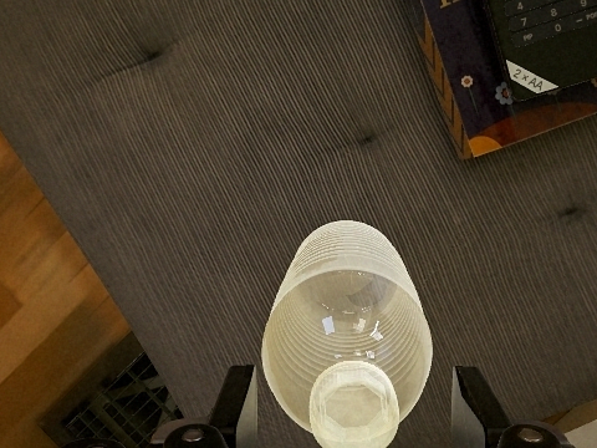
The camera's distance to pixel (222,0) comes out to 36.4 centimeters.
From the viewpoint of this photo, pixel (468,55) is 32.1 centimeters away.
In camera coordinates, pixel (443,235) has a depth of 36.2 centimeters.
In the comparison between pixel (353,13) and pixel (36,283), the closer to the camera is pixel (353,13).
The camera is separated from pixel (174,8) by 36.9 centimeters.
From the lens, pixel (448,243) is about 36.2 centimeters away.
